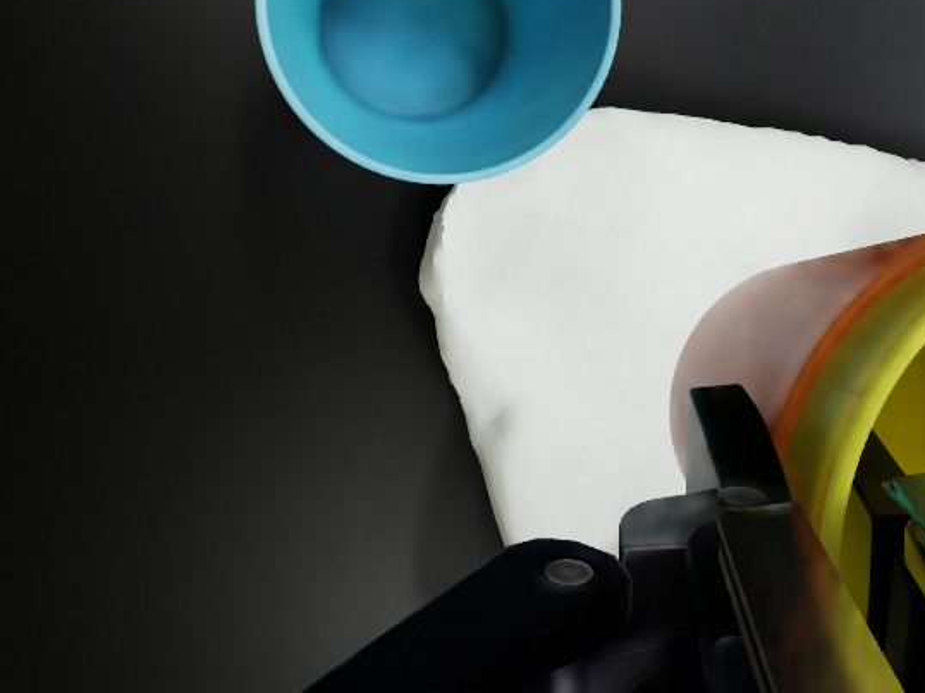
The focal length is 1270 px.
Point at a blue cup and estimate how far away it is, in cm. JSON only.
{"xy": [463, 36], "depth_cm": 35.9}
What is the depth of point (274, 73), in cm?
27.1
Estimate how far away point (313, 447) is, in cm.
36.4
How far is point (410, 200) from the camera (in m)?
0.365
